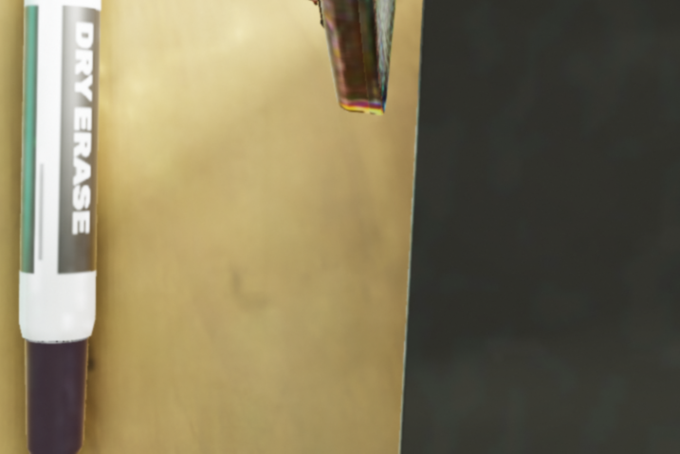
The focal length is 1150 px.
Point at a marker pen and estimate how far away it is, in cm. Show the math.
Location: (44, 307)
Edge pixels: (21, 140), (98, 141)
Span in the image = √((98 − 21)² + (141 − 140)²) = 77 px
Physical span ≈ 1.7 cm
Depth = focal length × physical span ÷ span in the image = 1150 × 1.7 ÷ 77 = 25.4 cm
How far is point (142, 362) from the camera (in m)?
0.280
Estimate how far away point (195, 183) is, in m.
0.279
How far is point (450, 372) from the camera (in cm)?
14.0
